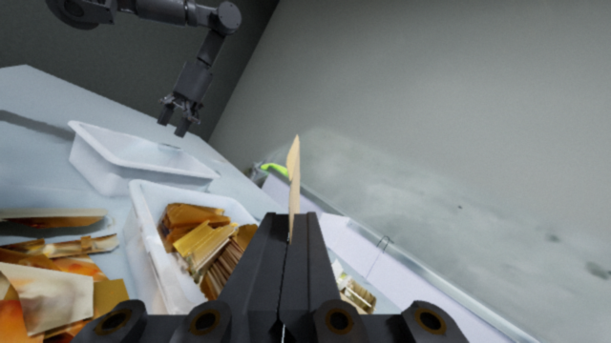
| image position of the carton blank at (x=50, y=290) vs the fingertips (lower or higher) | Lower. |
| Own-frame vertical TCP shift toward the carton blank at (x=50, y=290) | Down. |
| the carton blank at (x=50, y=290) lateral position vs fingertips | Left: 251 millimeters. |
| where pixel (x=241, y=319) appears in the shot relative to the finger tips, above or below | Below. |
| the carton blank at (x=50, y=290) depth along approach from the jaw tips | 77 millimeters. |
